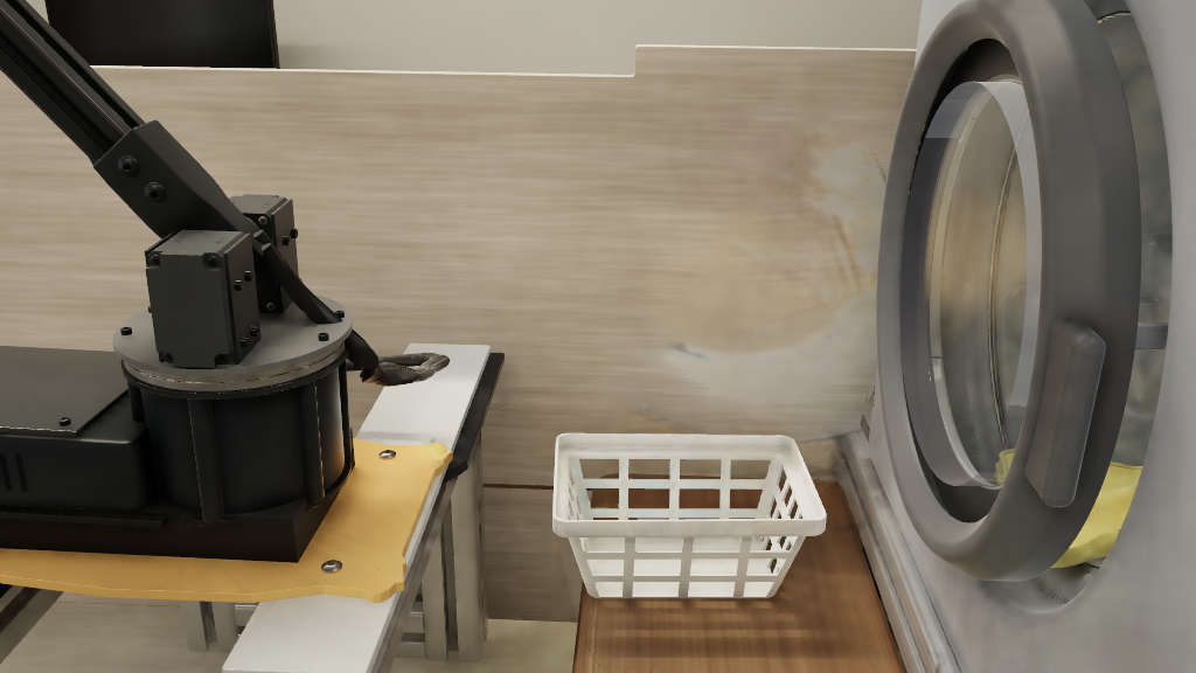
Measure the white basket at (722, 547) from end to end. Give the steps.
Real size ≈ 15.2 cm
Opposite edges: (552, 515), (826, 515)
Apparent size = 826 − 552 = 274 px
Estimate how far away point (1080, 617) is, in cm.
34.9
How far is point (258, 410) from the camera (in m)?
0.421
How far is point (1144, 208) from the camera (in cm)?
52.8
